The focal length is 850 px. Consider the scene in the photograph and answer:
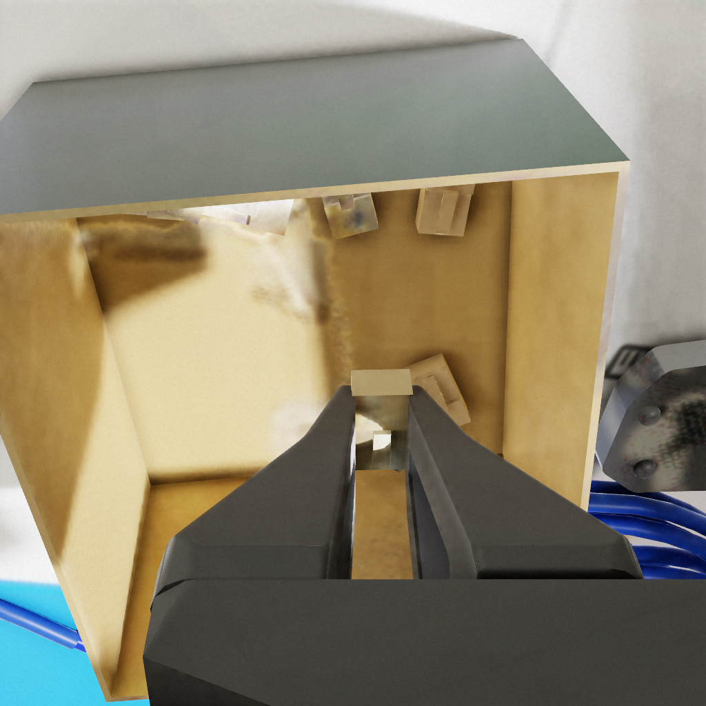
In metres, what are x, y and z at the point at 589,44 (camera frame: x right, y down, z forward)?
(0.056, -0.073, 0.200)

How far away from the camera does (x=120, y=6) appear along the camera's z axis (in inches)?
7.46

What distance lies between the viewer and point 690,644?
88 millimetres

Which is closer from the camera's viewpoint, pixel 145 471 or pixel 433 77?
pixel 433 77

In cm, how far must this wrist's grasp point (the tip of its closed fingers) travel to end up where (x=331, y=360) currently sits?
7.0

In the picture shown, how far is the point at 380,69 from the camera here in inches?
7.28

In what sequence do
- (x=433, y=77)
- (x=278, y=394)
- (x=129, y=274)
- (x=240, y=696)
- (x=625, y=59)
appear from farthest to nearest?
1. (x=278, y=394)
2. (x=129, y=274)
3. (x=625, y=59)
4. (x=433, y=77)
5. (x=240, y=696)

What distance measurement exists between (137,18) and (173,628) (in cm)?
14.9

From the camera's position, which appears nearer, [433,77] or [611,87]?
[433,77]

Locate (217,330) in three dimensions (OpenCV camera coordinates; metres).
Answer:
(-0.038, -0.006, 0.235)

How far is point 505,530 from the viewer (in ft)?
0.334

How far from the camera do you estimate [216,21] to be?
193 millimetres

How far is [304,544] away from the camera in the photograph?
9.8 centimetres

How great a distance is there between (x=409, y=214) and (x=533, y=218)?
3.6 centimetres

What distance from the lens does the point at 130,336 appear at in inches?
9.25

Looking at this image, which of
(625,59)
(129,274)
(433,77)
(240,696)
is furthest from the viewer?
(129,274)

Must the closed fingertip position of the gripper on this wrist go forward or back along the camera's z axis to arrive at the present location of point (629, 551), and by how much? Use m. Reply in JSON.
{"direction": "back", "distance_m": 0.075}

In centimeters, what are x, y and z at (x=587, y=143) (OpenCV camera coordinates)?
(3.8, -3.4, 13.9)

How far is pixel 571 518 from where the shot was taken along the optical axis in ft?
0.346

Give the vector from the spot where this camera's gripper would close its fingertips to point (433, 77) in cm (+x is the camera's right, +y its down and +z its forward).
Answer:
(1.1, -6.9, 0.2)

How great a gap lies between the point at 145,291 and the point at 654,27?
5.63 inches

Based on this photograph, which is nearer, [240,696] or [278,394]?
[240,696]

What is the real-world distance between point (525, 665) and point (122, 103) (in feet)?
0.461

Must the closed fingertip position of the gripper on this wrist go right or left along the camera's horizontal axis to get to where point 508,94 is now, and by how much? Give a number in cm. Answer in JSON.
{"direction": "right", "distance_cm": 2.4}

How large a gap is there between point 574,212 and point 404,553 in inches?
4.53

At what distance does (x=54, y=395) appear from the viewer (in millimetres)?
185

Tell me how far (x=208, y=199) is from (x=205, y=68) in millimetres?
76
